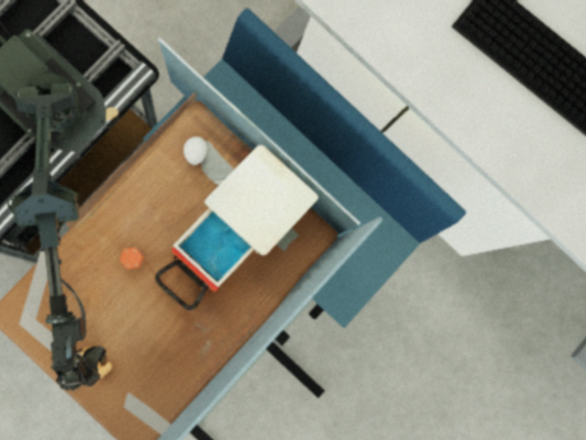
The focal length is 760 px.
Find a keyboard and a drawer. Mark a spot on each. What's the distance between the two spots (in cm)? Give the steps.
Keyboard: pixel (502, 27), depth ≈ 155.1 cm
Drawer: pixel (186, 267), depth ≈ 145.5 cm
Offset across the image ≈ 80.5 cm
Depth offset = 155.1 − 145.5 = 9.6 cm
Straight-line distance = √(offset across the image² + depth offset²) = √(80.5² + 9.6²) = 81.1 cm
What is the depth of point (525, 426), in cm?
221.4
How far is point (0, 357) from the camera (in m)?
2.122
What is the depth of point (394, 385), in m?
2.197
